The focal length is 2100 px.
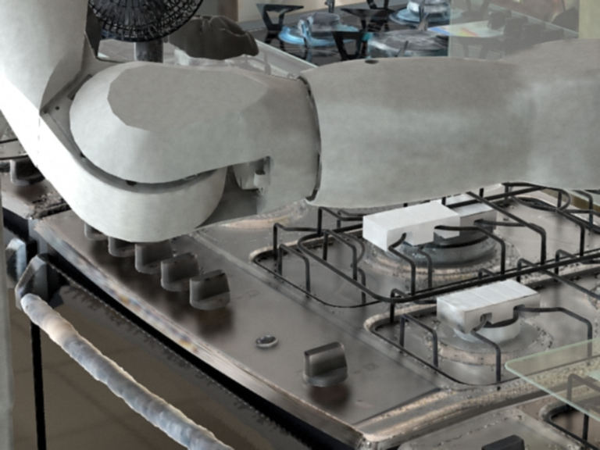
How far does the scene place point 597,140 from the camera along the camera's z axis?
1.497 metres

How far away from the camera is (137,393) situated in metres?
2.169

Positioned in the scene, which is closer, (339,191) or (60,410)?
(339,191)

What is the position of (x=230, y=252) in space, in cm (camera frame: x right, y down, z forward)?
(-7.6, 3.1, 231.6)

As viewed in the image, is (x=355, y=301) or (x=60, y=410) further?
(x=60, y=410)

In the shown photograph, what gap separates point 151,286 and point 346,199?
2.614 feet

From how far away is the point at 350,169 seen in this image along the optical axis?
145.2cm

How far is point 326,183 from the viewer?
145.8cm

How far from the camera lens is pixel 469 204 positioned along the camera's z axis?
2325 mm

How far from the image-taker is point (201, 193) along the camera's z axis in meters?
1.430

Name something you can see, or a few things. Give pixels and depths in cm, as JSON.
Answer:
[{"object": "black table fan", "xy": [149, 51], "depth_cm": 275.9}, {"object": "dark grey stove knob", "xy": [331, 362], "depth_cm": 197.9}, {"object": "dark grey cloth", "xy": [225, 40], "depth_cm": 291.6}]

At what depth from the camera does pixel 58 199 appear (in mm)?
2518

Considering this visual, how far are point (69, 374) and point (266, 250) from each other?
11.68 inches

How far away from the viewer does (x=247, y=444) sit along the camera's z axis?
6.823ft

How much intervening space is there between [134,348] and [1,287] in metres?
0.319

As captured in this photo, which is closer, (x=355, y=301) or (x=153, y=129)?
(x=153, y=129)

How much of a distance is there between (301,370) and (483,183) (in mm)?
565

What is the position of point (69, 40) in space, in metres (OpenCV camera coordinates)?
(-0.160, -0.128, 1.458)
